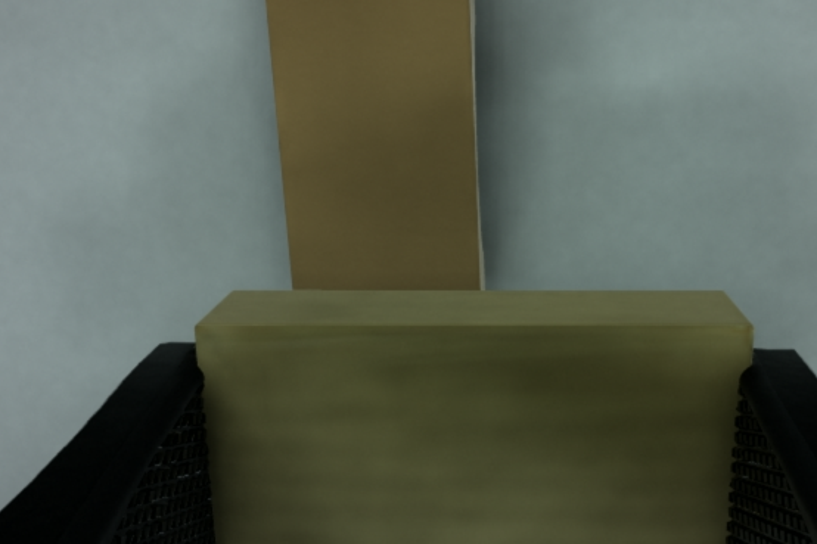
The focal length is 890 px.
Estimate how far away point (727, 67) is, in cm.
15.4
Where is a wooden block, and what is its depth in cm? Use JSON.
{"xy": [500, 459], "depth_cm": 9.6}
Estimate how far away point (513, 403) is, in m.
0.094
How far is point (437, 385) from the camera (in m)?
0.094
